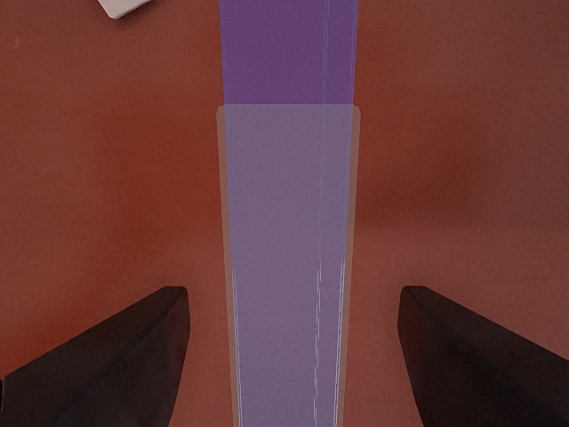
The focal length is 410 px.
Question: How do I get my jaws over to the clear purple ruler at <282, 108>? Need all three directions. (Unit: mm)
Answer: 2 to the left, 37 up, 23 forward

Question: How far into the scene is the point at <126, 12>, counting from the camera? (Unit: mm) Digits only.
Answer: 86

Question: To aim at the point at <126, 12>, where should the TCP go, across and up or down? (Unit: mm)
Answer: 35 to the left, 56 up

